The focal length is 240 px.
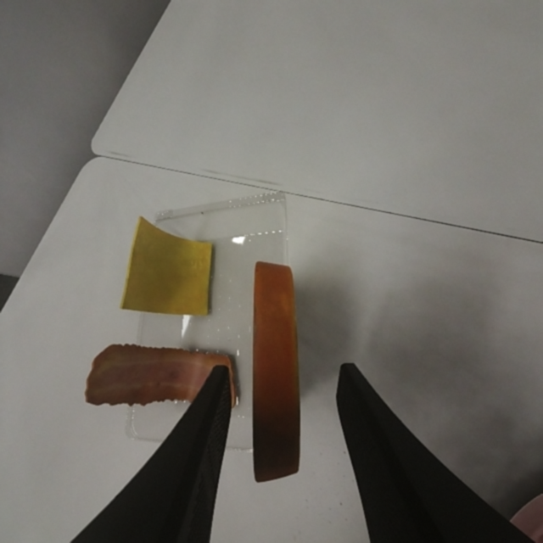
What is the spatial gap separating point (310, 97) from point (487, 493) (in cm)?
39.5

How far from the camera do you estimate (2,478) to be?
267mm

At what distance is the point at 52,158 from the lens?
1.146 feet

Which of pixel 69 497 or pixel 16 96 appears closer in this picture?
pixel 69 497

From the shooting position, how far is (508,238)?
19.8cm

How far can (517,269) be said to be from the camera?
0.626 ft

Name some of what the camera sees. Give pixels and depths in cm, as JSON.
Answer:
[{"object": "bread slice", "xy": [273, 371], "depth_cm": 9.1}, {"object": "yellow cheese slice", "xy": [165, 284], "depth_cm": 23.4}, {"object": "bacon slice", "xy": [159, 368], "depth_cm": 21.6}]

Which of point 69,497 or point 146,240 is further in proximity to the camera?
point 69,497

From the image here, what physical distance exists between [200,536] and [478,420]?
0.204 m

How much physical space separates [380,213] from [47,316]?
422mm

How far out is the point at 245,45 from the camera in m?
0.348

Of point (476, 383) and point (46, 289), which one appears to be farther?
point (46, 289)

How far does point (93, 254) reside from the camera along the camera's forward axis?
0.321 meters

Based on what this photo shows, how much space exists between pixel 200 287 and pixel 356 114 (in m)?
0.255

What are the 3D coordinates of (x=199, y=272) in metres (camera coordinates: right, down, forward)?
(-0.076, 0.001, 0.256)

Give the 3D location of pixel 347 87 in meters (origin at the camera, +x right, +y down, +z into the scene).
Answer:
(0.088, -0.214, 0.280)

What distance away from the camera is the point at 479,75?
241 mm

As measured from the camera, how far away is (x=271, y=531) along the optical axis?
7.44 inches
